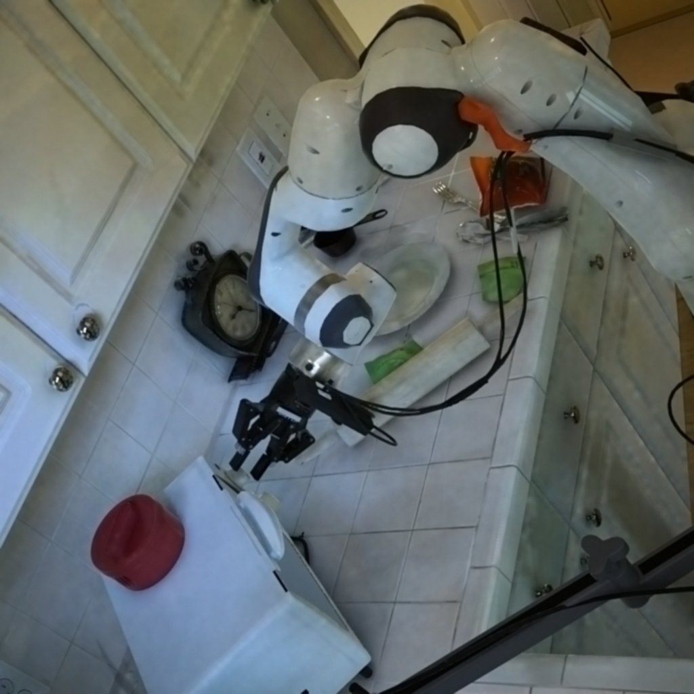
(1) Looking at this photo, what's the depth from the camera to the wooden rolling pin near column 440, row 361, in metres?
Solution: 1.58 m
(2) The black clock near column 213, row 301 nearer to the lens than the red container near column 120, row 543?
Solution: no
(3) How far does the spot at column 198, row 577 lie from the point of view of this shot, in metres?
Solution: 1.34 m
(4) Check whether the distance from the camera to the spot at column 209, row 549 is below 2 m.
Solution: yes
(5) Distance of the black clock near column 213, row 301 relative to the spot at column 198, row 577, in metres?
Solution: 0.63 m
